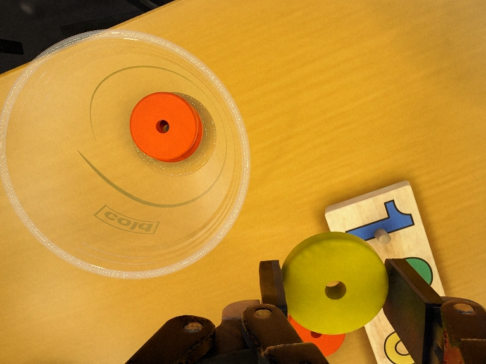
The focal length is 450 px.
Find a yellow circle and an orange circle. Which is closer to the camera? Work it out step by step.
Yellow circle: at (315, 252), depth ≈ 15.2 cm
Orange circle: at (150, 130), depth ≈ 25.0 cm
Depths: 15.2 < 25.0
Answer: yellow circle
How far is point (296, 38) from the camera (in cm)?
25.9
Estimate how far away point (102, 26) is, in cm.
114.1
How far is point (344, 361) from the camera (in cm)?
30.0
